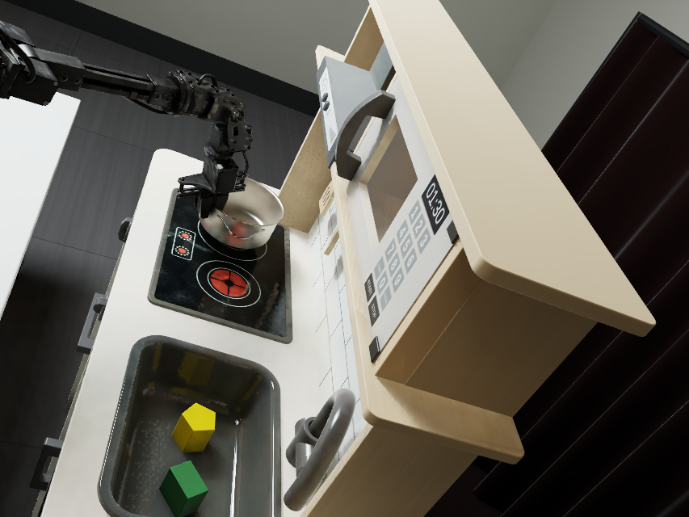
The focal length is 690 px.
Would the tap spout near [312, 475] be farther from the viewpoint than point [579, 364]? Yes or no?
no
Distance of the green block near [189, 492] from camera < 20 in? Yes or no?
no
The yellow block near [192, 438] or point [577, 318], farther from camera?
the yellow block near [192, 438]
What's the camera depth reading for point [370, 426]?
roughly 20.6 in
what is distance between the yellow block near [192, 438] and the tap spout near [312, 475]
roughly 8.0 in
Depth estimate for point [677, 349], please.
roughly 50.1 in
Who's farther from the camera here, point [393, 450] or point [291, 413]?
point [291, 413]
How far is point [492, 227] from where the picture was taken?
roughly 16.7 in
